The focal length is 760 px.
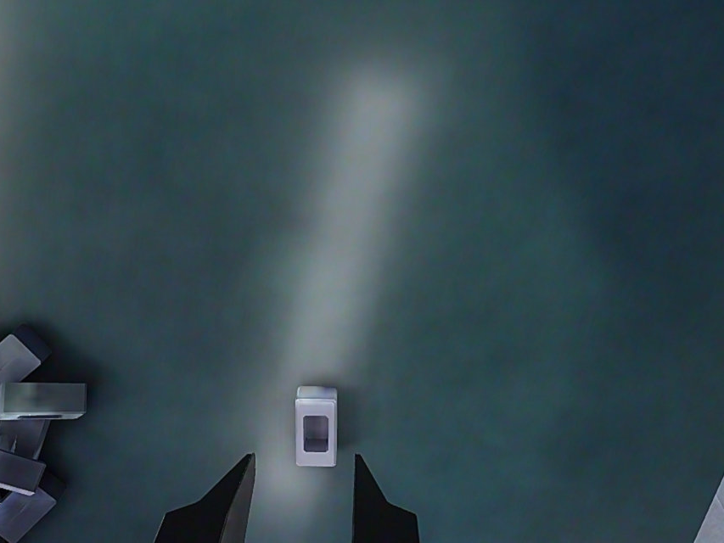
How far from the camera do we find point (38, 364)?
0.627 feet

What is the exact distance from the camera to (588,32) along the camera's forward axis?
174mm

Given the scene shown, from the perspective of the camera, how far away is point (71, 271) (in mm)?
192

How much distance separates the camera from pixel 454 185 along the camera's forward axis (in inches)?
7.27

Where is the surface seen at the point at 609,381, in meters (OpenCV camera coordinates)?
(0.065, 0.029, 0.200)

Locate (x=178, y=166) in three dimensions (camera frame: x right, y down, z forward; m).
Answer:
(-0.044, -0.025, 0.184)

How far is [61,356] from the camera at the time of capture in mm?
199

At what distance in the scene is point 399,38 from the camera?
0.572 ft

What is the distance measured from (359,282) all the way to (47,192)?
0.079m

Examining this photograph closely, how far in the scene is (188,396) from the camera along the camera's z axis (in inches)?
7.98

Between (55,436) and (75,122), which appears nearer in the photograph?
(75,122)

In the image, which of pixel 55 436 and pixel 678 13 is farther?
pixel 55 436

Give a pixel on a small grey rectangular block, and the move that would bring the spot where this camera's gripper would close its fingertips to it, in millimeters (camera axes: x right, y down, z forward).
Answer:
(311, 405), offset (1, -11, 12)

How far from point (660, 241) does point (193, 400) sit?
127mm

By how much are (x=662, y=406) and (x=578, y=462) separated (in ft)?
0.088

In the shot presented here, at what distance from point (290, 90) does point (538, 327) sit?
86mm

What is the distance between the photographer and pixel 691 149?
0.181m
